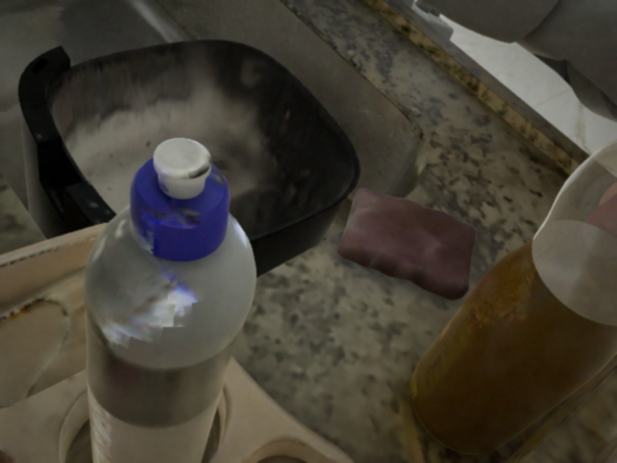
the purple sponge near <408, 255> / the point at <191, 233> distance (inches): 11
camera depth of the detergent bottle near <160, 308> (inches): 7
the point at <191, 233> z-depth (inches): 7
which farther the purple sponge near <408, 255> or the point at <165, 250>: purple sponge near <408, 255>
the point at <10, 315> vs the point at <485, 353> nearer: point at <485, 353>
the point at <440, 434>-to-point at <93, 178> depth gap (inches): 10
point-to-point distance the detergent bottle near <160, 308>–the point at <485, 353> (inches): 7
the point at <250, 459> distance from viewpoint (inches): 13
